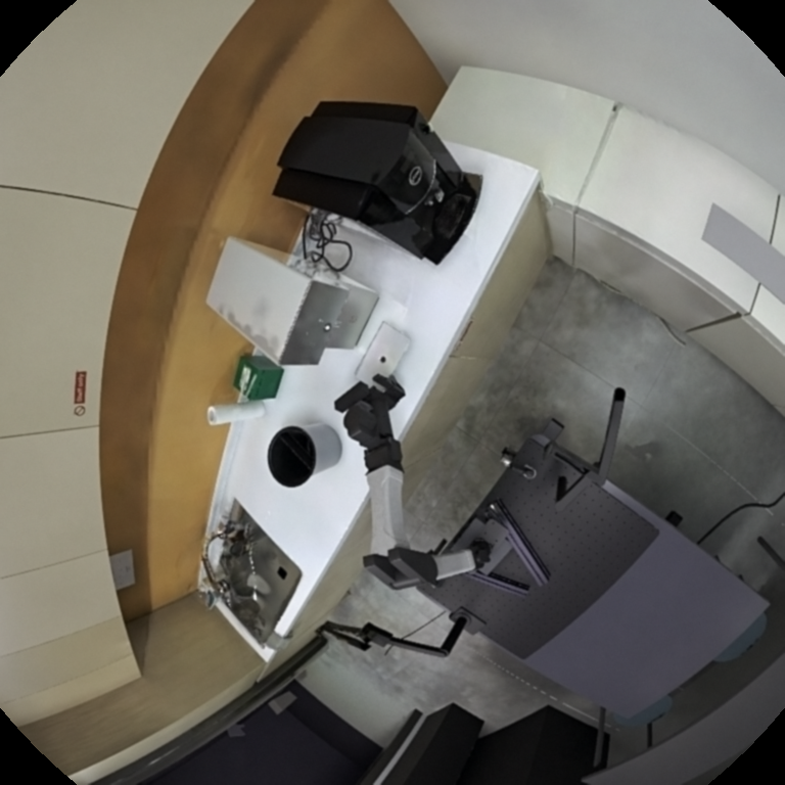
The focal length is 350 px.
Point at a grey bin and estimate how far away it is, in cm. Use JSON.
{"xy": [326, 447], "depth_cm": 98.2}
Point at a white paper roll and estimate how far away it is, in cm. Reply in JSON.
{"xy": [221, 414], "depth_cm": 104.2}
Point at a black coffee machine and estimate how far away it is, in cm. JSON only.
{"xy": [384, 150], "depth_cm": 54.1}
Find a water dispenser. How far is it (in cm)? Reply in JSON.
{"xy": [295, 331], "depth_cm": 62.7}
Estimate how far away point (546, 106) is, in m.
0.765
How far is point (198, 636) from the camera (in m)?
1.396
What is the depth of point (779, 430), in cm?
92.1
